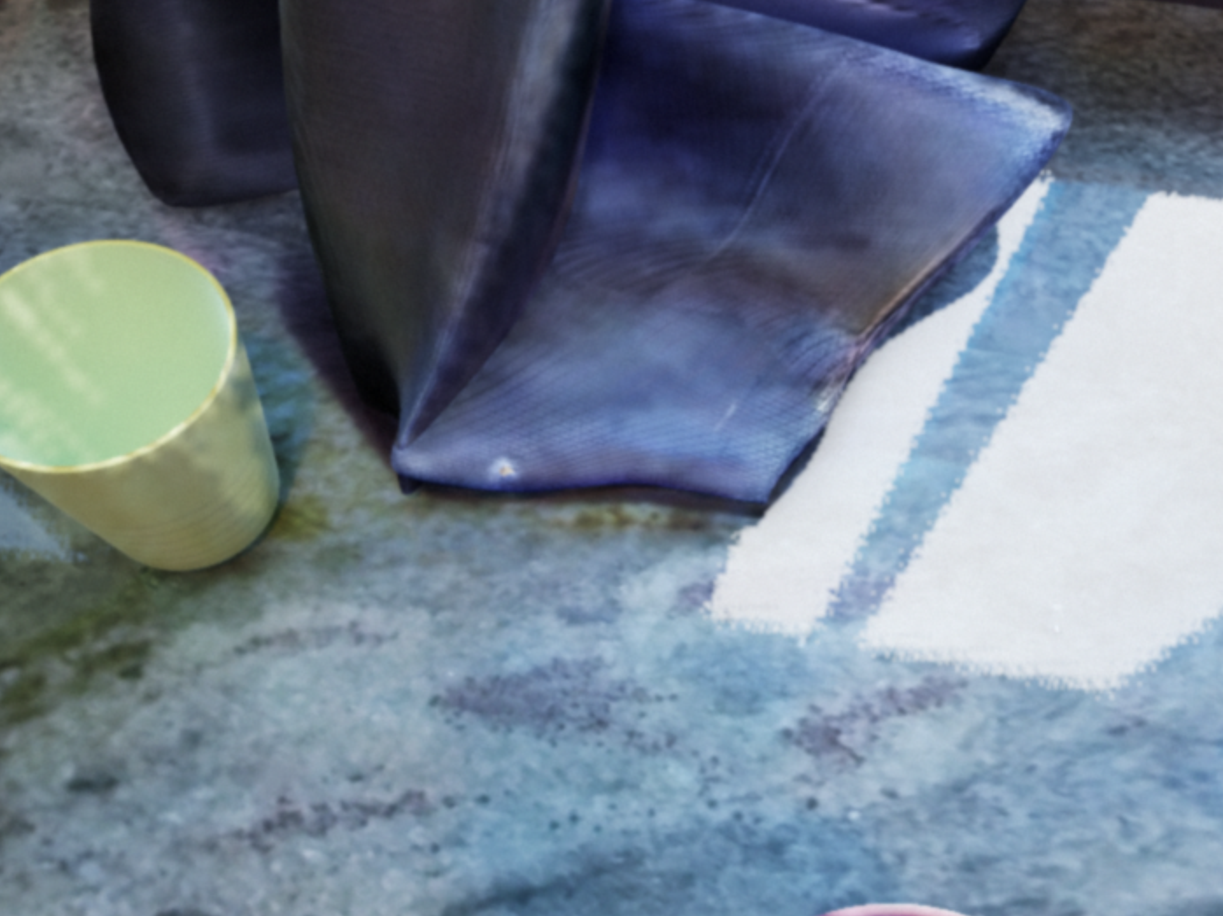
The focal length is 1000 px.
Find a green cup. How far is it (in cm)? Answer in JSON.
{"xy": [144, 414], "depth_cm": 33.6}
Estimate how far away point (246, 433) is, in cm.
28.9
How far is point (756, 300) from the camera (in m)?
0.378
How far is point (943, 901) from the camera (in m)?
0.296
